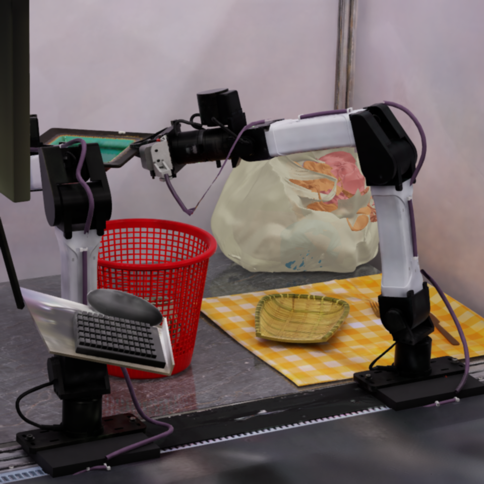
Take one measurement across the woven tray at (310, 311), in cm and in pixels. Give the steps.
Actual span ≈ 16.5 cm
Opposite edges: (254, 318), (346, 318)
Apparent span = 346 − 254 = 92 px
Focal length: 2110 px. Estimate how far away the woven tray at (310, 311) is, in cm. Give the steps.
Distance from the camera = focal length × actual span / apparent span = 2110 × 16.5 / 92 = 378.4 cm
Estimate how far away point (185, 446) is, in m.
3.334
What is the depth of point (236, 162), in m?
3.657
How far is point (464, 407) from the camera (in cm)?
352.0
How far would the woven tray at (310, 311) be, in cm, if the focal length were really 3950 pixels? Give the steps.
Distance from the camera = focal length × actual span / apparent span = 3950 × 16.5 / 92 = 708.4 cm
